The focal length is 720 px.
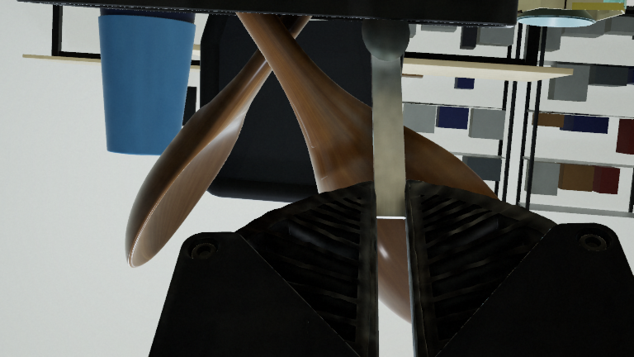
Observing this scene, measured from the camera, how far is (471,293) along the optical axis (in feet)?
0.488

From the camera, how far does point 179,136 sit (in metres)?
0.266

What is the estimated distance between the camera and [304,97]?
0.235 meters

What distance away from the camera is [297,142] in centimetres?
105.4

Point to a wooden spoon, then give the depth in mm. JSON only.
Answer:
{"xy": [163, 185], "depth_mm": 257}

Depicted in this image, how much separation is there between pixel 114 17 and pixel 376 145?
0.379m

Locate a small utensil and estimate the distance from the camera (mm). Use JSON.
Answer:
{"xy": [385, 84], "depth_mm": 215}

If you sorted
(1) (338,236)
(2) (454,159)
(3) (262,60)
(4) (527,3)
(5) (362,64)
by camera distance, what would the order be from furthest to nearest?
(5) (362,64), (4) (527,3), (3) (262,60), (2) (454,159), (1) (338,236)

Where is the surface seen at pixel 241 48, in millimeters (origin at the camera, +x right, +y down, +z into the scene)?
(-110, -189, 1046)

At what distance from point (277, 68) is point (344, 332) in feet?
0.374

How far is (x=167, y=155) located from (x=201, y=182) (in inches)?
2.32

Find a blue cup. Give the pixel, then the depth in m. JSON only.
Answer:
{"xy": [150, 97], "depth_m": 0.538}

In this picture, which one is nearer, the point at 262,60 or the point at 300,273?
the point at 300,273

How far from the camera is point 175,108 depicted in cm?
55.4

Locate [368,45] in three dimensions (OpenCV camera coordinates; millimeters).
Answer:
(16, -40, 217)

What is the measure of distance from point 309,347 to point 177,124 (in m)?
0.449

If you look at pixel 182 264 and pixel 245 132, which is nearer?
pixel 182 264

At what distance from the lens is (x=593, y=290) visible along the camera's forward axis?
136 mm

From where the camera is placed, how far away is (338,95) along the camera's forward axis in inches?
9.15

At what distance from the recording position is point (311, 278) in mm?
161
